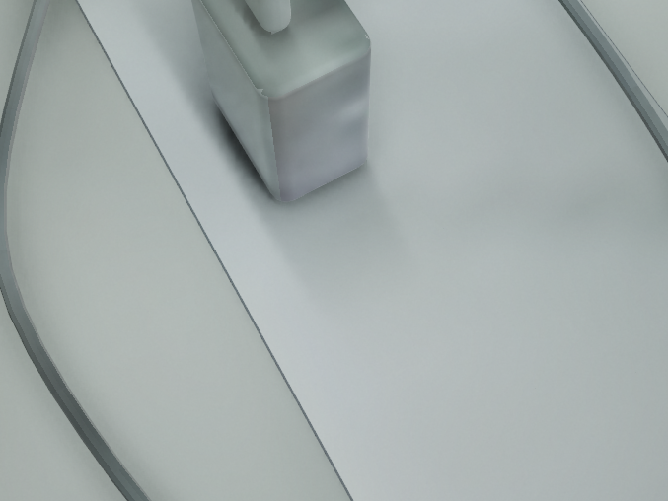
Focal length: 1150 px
what's the real distance the point at 25,317 to the white charger at 283,50
(in mm) Return JSON.

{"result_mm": 83}

distance from camera to the white charger at 283,50? (in mm) Return JSON.

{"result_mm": 221}

Say the depth of the point at 545,105. (in mm) Return JSON.

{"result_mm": 274}

In this picture, how far from the camera is the point at 25,317? (in mm) Return JSON.

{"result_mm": 251}

Let me know the depth of the point at 192,424. (in mm) Return JSON.

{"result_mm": 247}

Give me the range from the camera to the point at 291,474. (in mm) Return JSON.

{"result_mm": 242}

How far away does the point at 534,90 sit from the point where this was shot? (in mm) Return JSON.

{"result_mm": 275}

Roughly how far is the point at 47,28 from the point at 664,192 in the actual scene? (in mm) Return JSON.

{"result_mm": 154}

